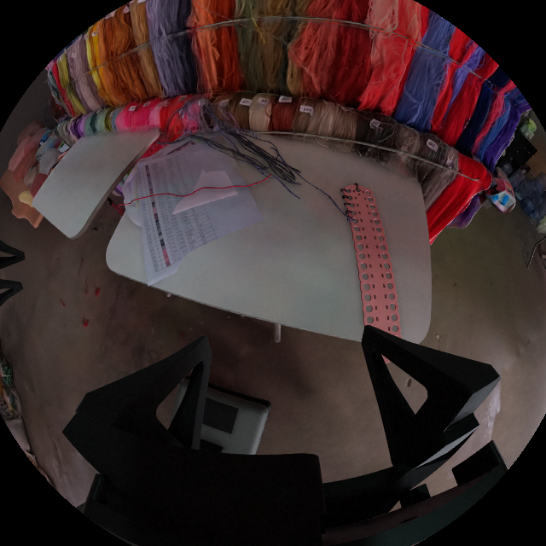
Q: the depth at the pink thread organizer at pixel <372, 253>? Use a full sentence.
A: From where the picture was taken, the pink thread organizer at pixel <372, 253> is about 29.8 centimeters away.
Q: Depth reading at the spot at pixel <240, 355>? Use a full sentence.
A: The scene depth at the spot at pixel <240, 355> is 111.2 centimeters.
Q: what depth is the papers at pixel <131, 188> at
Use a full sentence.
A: The scene depth at the papers at pixel <131, 188> is 36.1 centimeters.
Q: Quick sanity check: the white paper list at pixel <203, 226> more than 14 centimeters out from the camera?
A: Yep.
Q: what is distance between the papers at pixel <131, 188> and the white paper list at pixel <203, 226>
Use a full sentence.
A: The actual distance between the papers at pixel <131, 188> and the white paper list at pixel <203, 226> is close to 22.5 centimeters.
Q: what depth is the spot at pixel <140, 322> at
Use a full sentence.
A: From where the picture was taken, the spot at pixel <140, 322> is about 117.8 centimeters away.
